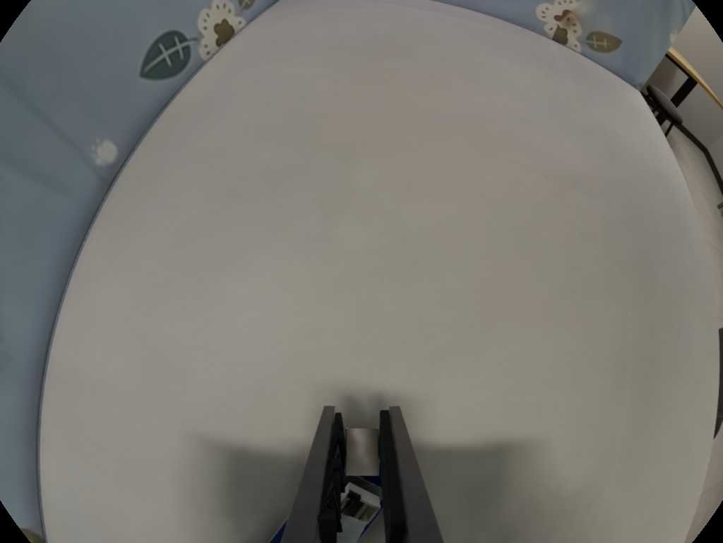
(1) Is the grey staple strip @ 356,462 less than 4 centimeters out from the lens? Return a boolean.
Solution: False
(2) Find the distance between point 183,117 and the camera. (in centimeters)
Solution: 20.2 centimeters
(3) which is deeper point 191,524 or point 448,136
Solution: Point 448,136
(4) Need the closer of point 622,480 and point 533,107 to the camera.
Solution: Point 622,480
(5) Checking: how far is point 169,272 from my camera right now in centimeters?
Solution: 15.4 centimeters
